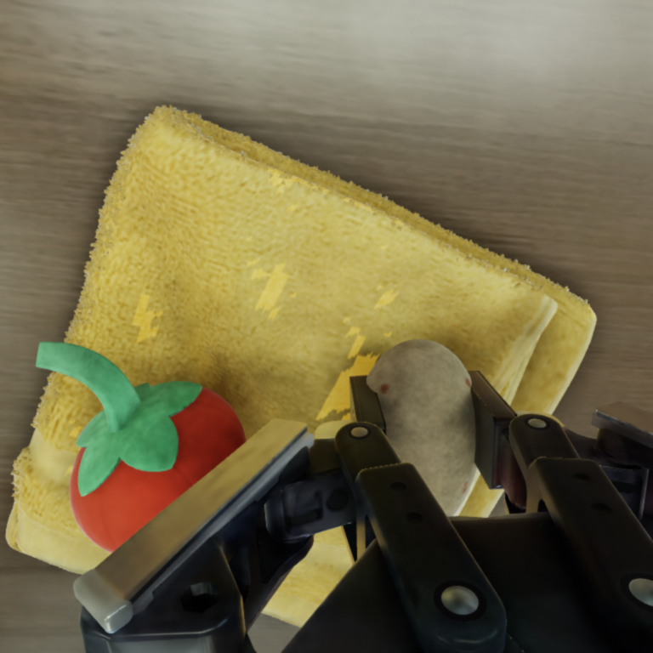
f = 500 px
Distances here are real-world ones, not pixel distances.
point-to-point distance point (178,115)–point (536,102): 12.1 centimetres
point (536,102) depth value: 17.5 centimetres
estimated 3D distance, point (460,343) to point (47,621): 22.0 centimetres
point (460,343) camera depth: 18.1 centimetres
